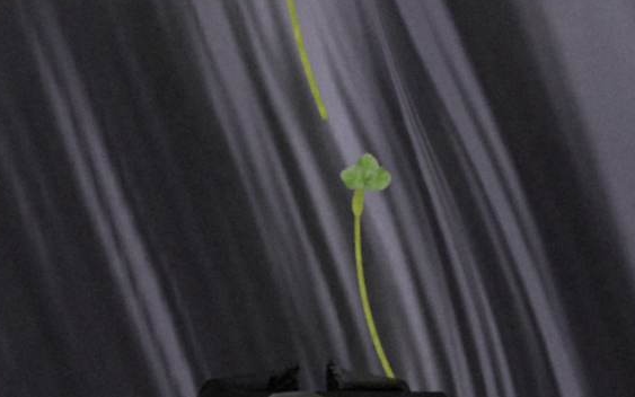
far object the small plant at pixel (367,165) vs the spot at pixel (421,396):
small plant at pixel (367,165)
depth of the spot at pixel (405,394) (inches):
5.0
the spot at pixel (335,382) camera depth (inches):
5.4
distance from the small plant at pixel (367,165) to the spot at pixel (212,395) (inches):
7.1
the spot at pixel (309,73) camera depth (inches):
10.8
